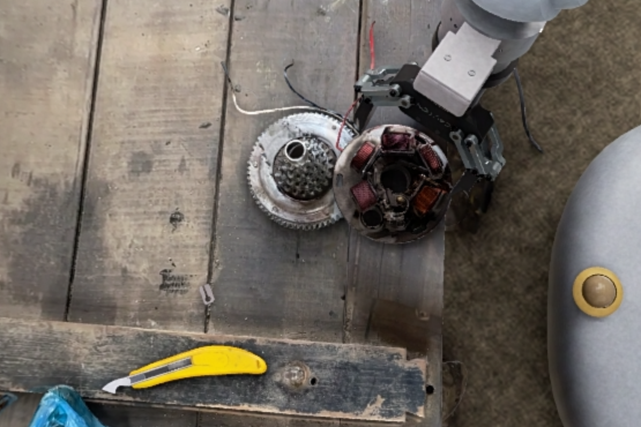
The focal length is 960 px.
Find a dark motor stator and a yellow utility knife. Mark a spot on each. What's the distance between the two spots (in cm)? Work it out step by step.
Dark motor stator: pixel (435, 184), depth ≈ 92.9 cm
Yellow utility knife: pixel (198, 357), depth ≈ 91.4 cm
Gap in the image plane ≈ 28.1 cm
Depth gap = 92.9 − 91.4 = 1.5 cm
Total distance = √(gap in the image plane² + depth gap²) = √(28.1² + 1.5²) = 28.1 cm
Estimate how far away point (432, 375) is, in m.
0.917
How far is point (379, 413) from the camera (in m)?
0.896
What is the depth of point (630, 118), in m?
1.569
